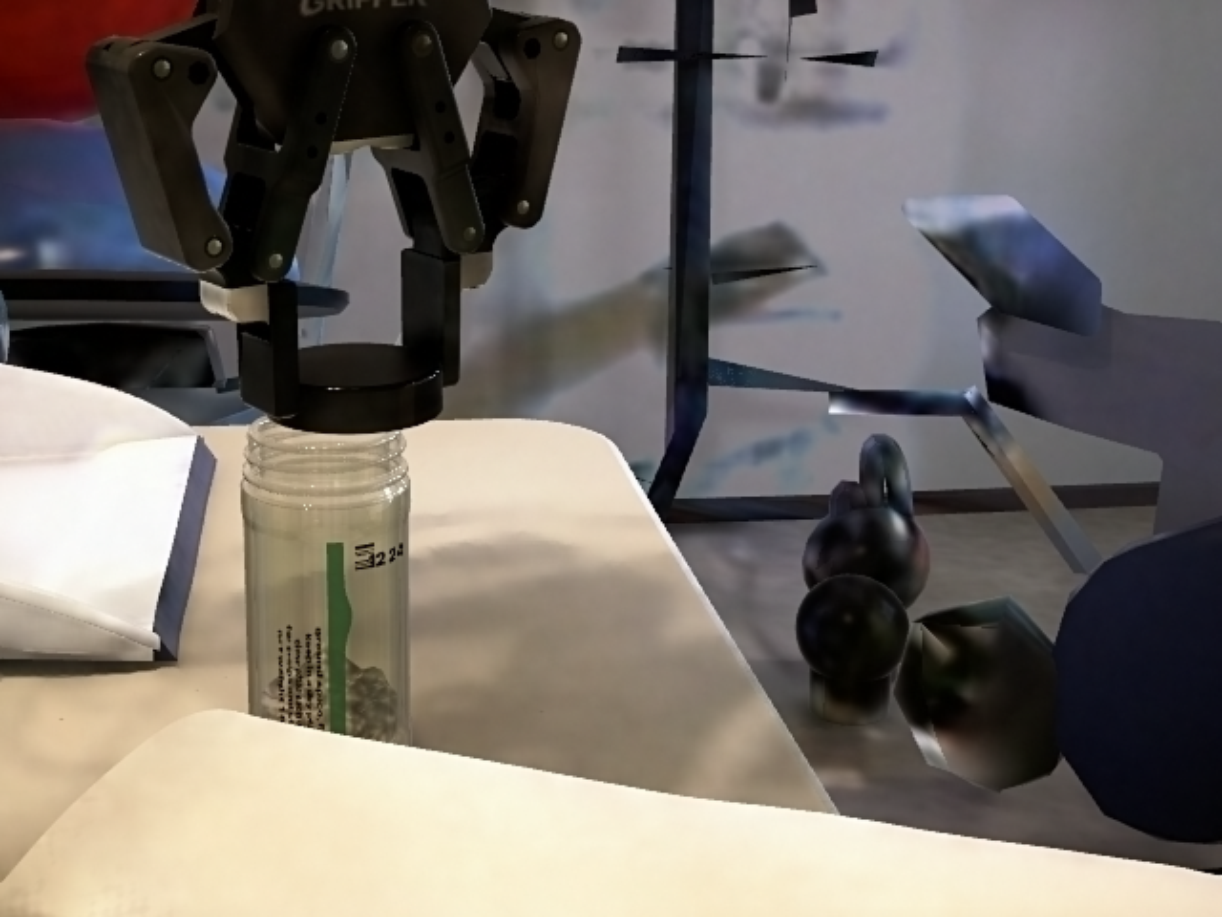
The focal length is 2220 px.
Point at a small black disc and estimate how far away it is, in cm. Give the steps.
Pixel: (329, 383)
Edges: (300, 388), (442, 388)
Size in the image = 442 - 300 = 142 px
Physical size: about 4.1 cm
Depth = focal length * physical size / size in the image = 2220 * 4.1 / 142 = 64.1 cm
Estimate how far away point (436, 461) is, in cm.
93.9
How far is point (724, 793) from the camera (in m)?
0.635
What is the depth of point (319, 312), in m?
2.412
